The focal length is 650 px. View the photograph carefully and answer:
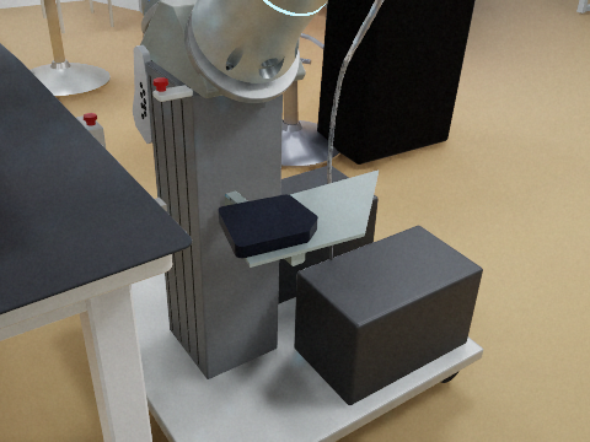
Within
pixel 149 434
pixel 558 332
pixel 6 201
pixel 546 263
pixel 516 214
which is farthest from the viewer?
pixel 516 214

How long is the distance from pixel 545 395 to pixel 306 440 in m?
0.577

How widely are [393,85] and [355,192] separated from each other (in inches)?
45.57

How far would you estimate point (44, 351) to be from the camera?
148.2cm

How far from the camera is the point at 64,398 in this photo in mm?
1369

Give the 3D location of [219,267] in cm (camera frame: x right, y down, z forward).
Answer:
(-13.2, 8.0, 115.0)

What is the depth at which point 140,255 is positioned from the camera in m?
0.527

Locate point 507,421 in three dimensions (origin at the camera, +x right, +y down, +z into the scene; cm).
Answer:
(43.9, 41.6, 133.5)

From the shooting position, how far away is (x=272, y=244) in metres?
0.927

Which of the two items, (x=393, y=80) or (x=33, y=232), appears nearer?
(x=33, y=232)

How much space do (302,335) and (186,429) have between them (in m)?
0.279

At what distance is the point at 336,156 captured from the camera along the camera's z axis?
229.9 cm

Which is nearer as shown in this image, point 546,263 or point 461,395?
point 461,395

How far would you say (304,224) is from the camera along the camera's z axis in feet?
3.149

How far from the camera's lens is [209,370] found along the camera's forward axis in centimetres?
125.9

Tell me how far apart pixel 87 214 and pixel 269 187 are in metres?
0.572

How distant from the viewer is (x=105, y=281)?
0.524 m
